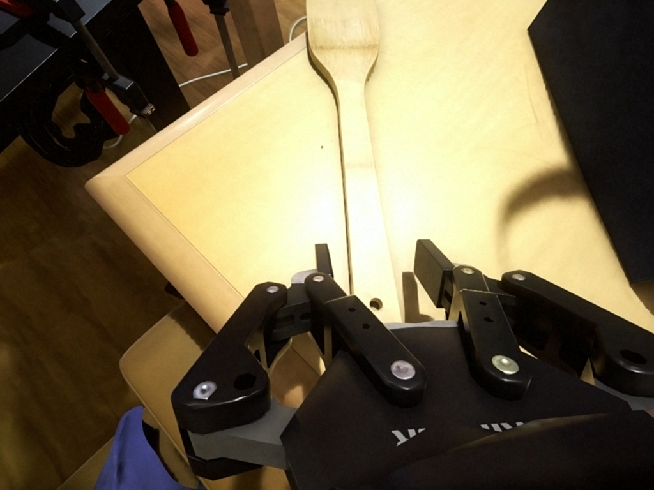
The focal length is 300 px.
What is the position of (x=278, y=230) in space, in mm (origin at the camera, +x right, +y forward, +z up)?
(-31, 198, 9)

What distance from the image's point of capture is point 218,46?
53.66 inches

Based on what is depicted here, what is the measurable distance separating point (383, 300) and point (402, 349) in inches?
3.72

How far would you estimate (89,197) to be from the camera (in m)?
1.072

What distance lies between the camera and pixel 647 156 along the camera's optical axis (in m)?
0.178

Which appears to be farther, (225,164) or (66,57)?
(66,57)

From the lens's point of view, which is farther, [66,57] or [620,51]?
[66,57]

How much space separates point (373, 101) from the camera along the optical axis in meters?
0.239

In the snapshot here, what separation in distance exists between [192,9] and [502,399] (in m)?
1.929

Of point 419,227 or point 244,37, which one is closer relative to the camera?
point 419,227

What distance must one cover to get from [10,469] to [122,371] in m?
0.975

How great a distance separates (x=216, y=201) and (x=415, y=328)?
0.159 meters

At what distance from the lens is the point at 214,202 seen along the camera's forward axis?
0.670ft

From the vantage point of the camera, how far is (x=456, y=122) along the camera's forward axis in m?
0.233

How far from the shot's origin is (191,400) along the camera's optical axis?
7.2 cm

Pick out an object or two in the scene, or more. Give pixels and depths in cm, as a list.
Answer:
- wooden spatula (331, 50): 24.5 cm

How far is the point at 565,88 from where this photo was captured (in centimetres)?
22.9

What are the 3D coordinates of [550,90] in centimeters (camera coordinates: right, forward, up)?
(18.0, 24.4, 12.4)
